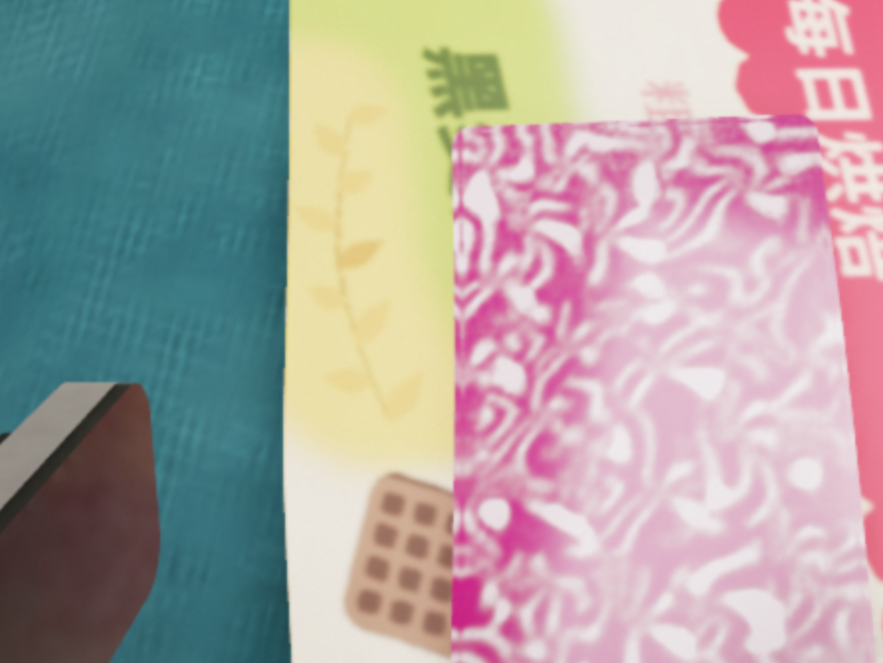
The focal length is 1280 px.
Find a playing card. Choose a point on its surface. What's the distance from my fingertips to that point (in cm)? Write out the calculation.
Where the fingertips would meet: at (546, 458), depth: about 13.1 cm
Playing card: at (737, 473), depth: about 18.1 cm
Ahead = object depth - fingertip depth = 18.1 - 13.1 = 5.0 cm
Right of the fingertips: about 2.6 cm
Down from the fingertips: about 1.2 cm
Distance = sqrt(ahead^2 + right^2 + down^2) = sqrt(5.0^2 + 2.6^2 + 1.2^2) = 5.8 cm
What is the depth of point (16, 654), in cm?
9.6
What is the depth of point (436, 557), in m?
0.180
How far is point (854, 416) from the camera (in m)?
0.186
